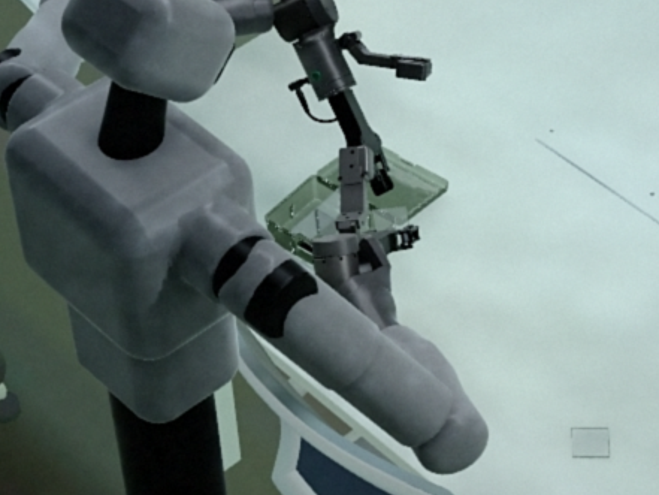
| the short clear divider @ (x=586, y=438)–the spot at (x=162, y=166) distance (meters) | 0.79 |
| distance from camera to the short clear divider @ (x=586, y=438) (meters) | 3.03 |
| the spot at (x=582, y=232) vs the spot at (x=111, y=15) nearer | spot at (x=111, y=15) |
